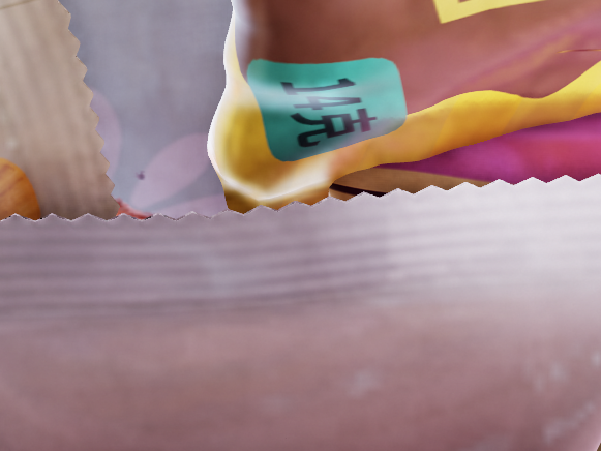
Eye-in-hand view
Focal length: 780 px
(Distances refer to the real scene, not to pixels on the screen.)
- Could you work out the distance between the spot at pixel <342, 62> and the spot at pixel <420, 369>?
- around 0.030 metres
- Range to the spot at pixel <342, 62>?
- around 0.066 metres
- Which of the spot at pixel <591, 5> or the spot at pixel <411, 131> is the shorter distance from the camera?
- the spot at pixel <591, 5>
